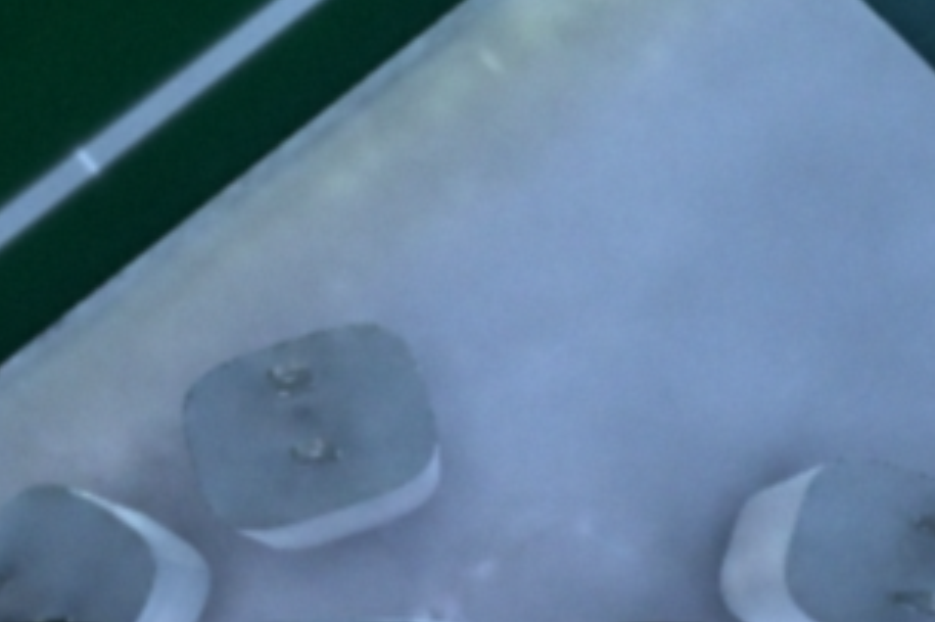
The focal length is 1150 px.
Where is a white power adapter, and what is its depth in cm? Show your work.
Position in the image: (351, 448)
Edges: (196, 477), (428, 400)
Span in the image = √((428 − 196)² + (477 − 400)²) = 244 px
Physical span ≈ 4.0 cm
Depth = focal length × physical span ÷ span in the image = 1150 × 4.0 ÷ 244 = 18.9 cm
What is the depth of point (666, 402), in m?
0.239
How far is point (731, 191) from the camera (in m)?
0.249
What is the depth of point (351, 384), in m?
0.193
